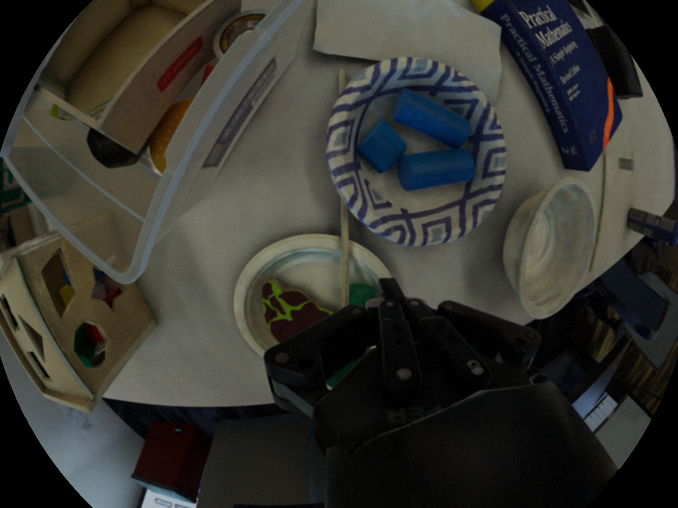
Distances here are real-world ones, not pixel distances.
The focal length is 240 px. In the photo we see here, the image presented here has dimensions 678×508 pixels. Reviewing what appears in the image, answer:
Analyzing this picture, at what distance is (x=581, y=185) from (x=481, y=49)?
16.7 cm

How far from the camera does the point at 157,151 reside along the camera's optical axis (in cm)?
14.8

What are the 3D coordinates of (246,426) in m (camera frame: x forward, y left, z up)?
(1.245, 0.609, -1.141)

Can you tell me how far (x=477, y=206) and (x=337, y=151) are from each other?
12.2 centimetres

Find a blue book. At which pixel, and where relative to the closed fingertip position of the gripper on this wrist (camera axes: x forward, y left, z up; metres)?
[549,77], offset (-0.034, -0.188, 0.210)

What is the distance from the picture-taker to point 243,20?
0.336 ft

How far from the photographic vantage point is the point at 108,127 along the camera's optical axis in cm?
7.6

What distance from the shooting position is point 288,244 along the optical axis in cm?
19.0

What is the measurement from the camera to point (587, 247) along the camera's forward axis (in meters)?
0.18

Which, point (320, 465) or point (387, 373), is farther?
point (320, 465)

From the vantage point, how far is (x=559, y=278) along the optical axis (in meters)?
0.22

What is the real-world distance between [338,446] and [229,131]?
0.570 feet

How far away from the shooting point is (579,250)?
19.5 centimetres

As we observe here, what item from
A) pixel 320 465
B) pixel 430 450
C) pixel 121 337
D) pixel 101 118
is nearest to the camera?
pixel 430 450

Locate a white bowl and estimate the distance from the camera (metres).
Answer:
[545,220], 0.220 metres

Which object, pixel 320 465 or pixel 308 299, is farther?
pixel 320 465

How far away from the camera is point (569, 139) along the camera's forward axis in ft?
0.56

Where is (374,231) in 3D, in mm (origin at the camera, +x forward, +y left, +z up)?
(174, -25, 16)

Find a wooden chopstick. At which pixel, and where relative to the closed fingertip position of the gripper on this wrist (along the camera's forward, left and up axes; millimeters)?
[346, 273], offset (22, 27, 10)

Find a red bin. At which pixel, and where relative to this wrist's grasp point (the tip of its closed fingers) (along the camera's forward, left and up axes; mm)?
[179, 475], offset (734, 1119, -1484)

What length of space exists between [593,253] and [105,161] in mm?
648
